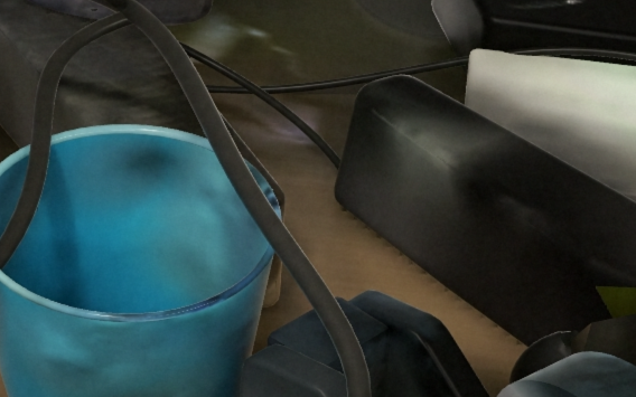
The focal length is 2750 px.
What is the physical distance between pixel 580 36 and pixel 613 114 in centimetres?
3.2

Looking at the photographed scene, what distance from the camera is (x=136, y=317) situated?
0.66 meters

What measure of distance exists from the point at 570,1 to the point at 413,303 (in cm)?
12.6

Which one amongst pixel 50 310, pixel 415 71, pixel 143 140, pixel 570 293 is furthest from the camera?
pixel 415 71

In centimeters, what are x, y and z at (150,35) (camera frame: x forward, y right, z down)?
(74.7, -4.6, -4.5)

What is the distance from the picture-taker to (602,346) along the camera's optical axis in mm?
699

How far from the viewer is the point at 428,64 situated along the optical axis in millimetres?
878

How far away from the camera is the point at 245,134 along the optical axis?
87.0cm

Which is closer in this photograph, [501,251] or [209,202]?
[209,202]

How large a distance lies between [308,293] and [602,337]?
0.267 ft

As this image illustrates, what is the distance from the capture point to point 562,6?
0.88 meters

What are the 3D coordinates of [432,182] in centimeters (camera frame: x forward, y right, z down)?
(80.9, 3.4, -0.5)

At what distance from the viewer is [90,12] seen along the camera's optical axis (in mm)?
838

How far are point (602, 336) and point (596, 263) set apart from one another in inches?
3.03

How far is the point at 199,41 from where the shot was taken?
0.91 metres

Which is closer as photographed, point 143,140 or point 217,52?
point 143,140

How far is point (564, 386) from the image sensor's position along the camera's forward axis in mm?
633

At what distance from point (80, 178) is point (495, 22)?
0.627 feet

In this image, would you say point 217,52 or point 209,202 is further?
point 217,52

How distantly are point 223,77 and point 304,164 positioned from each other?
2.01 inches

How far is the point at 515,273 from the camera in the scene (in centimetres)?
79.2

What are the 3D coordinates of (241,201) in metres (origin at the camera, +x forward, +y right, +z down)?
(0.718, -0.020, 0.001)

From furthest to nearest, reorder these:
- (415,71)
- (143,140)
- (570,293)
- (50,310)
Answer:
(415,71) → (570,293) → (143,140) → (50,310)
